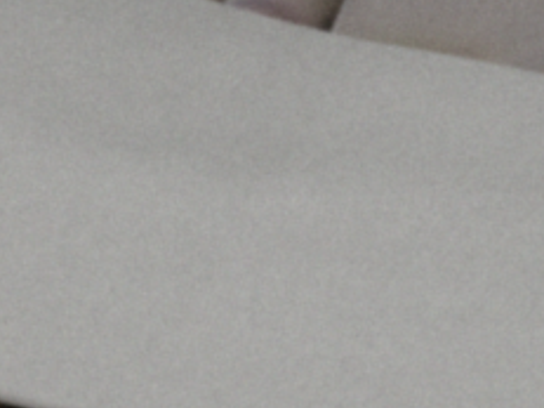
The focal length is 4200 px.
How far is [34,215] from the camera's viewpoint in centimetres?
78.3

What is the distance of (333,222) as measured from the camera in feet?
2.50

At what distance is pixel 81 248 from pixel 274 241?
37mm

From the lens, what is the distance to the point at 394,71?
79.9cm

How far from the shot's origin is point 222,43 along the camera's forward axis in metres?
0.81

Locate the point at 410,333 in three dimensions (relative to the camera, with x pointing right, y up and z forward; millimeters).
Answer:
(24, -23, 735)

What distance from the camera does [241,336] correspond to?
0.75 m

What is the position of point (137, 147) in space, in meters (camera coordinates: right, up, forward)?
(-0.025, 0.011, 0.796)

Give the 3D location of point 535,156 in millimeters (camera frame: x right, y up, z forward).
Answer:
(48, 9, 766)

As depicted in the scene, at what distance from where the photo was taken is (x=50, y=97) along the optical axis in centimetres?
81.3

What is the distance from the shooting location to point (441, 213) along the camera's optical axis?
75.6cm

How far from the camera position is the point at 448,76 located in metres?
0.79

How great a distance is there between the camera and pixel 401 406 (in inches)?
28.43
